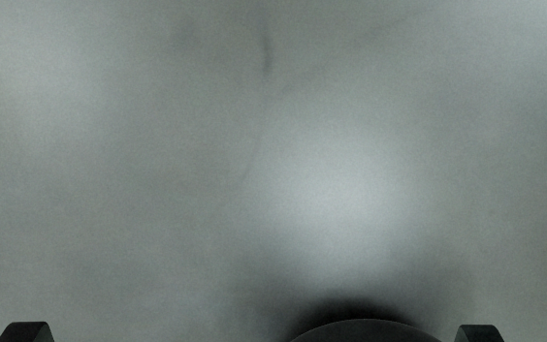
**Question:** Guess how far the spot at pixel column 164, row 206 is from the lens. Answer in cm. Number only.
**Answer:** 25.6

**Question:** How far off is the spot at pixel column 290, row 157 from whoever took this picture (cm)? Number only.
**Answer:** 23.8

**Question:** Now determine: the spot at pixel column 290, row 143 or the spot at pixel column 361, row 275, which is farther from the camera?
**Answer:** spot at pixel column 361, row 275

